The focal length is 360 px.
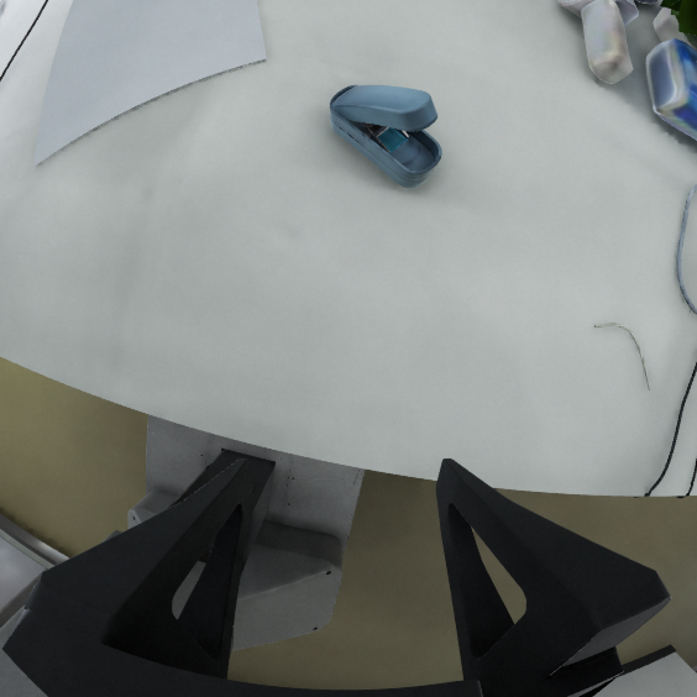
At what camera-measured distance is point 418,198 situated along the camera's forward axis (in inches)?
7.62

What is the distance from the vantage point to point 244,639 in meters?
0.52

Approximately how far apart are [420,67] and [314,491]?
2.419 ft

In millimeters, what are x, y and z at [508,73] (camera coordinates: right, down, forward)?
(114, -204, 187)

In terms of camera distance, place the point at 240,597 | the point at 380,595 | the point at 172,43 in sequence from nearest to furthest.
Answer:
the point at 172,43, the point at 240,597, the point at 380,595

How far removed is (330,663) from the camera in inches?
39.78

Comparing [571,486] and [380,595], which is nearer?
[571,486]

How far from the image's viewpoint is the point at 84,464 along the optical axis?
95.5 centimetres

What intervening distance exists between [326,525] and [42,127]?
824 mm

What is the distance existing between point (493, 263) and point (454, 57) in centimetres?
15.9

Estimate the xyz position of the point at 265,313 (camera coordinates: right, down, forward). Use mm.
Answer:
(-47, -20, 197)

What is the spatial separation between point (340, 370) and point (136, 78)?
27.2cm

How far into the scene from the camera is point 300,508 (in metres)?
0.72

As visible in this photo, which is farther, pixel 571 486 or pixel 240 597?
pixel 240 597

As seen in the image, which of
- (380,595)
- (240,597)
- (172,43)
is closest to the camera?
(172,43)

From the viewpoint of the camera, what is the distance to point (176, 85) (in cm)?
18.5

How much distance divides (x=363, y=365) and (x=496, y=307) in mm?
86

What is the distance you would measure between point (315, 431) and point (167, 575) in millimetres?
152

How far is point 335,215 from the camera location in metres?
0.19

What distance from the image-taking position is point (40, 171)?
188mm

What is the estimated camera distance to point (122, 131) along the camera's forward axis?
0.19 metres

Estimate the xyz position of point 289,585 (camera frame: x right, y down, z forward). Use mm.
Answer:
(-115, 441, 557)

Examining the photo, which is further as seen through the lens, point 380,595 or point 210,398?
point 380,595
